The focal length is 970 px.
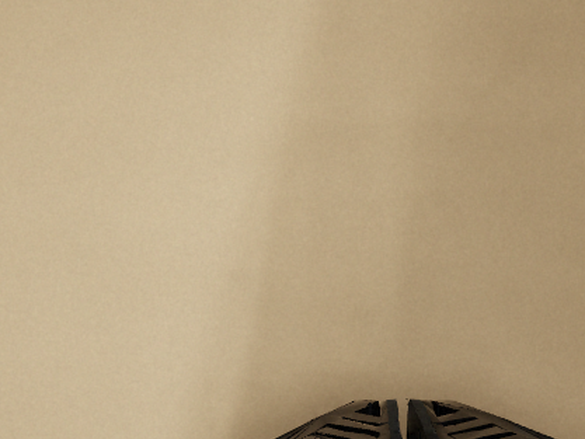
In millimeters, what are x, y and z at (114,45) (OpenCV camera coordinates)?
(-29, -28, 162)

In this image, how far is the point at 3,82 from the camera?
6.26 inches

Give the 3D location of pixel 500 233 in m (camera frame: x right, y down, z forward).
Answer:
(0.030, 0.002, 0.142)

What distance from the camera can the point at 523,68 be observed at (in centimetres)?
15.7

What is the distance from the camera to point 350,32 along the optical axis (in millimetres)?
162

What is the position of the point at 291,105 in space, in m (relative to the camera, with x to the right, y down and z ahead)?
(0.000, -0.018, 0.155)

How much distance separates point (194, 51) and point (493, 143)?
5.1 cm

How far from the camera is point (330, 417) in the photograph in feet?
0.359

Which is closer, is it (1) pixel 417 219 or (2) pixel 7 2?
(1) pixel 417 219

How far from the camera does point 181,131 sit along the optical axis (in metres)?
0.153

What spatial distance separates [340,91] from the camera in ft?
0.511

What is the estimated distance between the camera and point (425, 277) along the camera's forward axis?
138 mm

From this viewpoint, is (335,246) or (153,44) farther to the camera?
(153,44)

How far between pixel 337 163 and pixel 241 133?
0.052 ft

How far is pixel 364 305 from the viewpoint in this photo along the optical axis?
5.36 inches

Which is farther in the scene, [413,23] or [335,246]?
[413,23]

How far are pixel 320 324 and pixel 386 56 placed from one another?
0.161ft

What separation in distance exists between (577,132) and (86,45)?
0.080 metres

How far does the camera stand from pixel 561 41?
0.160m

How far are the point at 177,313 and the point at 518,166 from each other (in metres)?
0.056
